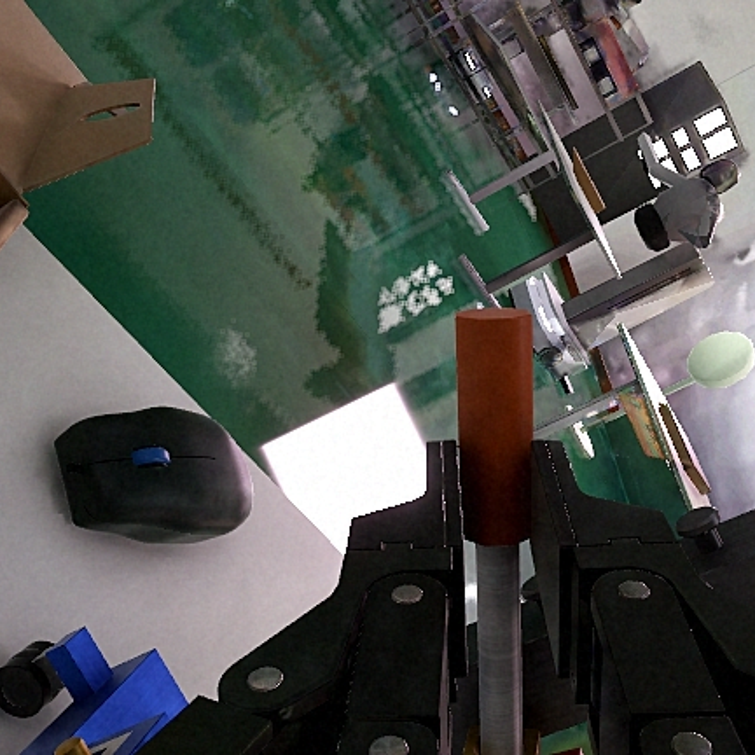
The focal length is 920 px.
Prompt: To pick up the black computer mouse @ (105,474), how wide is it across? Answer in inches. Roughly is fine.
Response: Just about 2 inches.

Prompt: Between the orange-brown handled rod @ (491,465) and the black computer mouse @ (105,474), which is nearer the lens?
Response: The nearer one is the orange-brown handled rod.

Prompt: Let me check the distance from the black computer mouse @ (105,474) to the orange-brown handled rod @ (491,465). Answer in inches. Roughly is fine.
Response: Around 9 inches.

